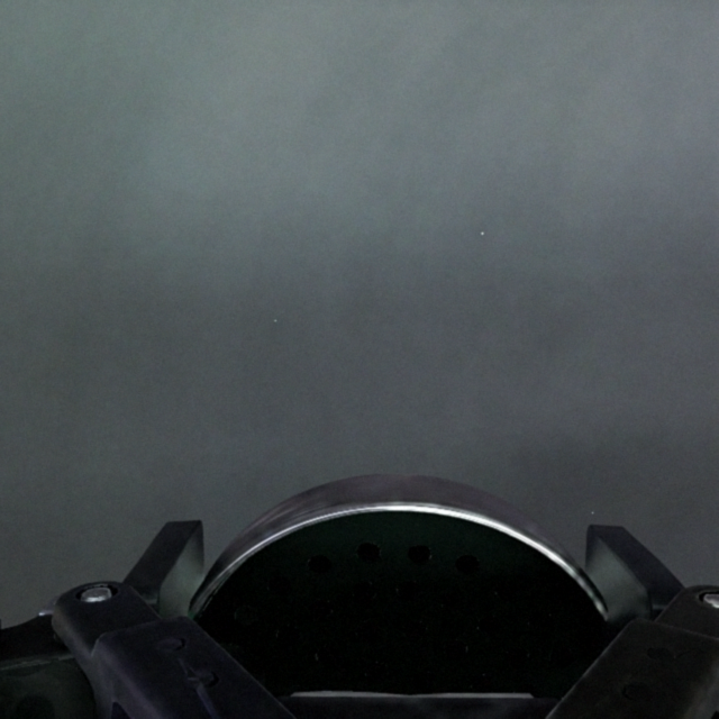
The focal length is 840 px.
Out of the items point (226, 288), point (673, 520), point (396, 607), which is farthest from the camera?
point (673, 520)

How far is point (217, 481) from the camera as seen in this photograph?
0.916 feet

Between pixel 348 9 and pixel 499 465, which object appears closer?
pixel 348 9

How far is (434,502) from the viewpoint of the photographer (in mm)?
144

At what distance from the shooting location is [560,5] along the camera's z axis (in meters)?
0.237

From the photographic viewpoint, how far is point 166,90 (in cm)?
24.3

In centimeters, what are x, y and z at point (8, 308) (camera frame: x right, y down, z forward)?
(-11.0, -1.6, 26.2)

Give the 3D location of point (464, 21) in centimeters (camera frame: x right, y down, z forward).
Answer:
(3.0, -9.6, 23.9)

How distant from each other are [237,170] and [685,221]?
137 mm

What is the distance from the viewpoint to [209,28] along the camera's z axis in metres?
0.239

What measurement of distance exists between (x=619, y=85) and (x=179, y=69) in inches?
5.03

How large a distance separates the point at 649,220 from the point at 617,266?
0.65 inches

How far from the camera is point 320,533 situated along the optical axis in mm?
149

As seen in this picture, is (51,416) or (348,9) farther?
(51,416)

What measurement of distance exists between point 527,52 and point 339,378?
112 mm

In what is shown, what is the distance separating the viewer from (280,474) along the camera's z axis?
279mm

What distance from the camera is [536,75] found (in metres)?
0.243
